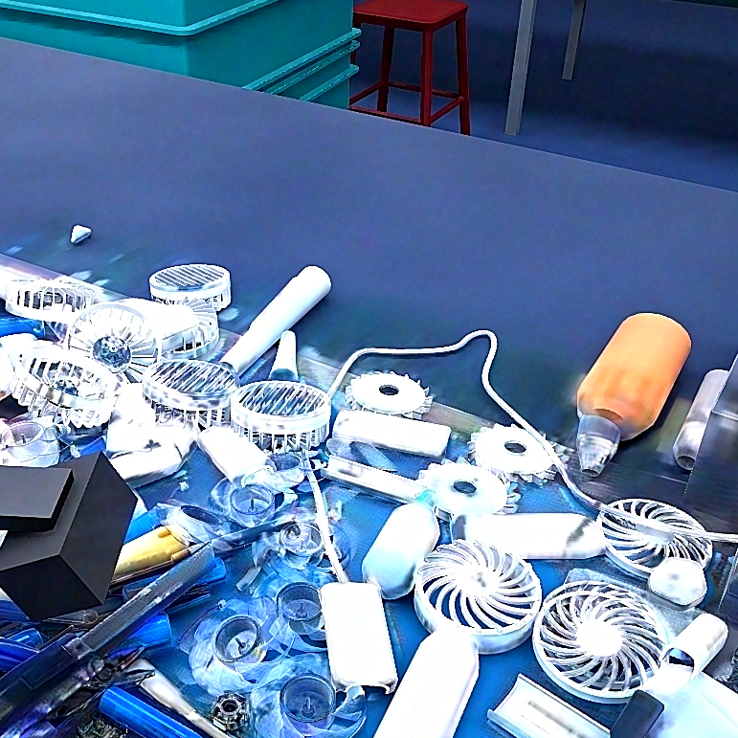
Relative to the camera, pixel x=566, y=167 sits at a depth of 982 mm.
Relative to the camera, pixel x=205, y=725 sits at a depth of 402 mm.
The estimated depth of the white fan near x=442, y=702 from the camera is 408 mm.
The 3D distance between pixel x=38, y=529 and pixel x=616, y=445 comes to 398 mm.
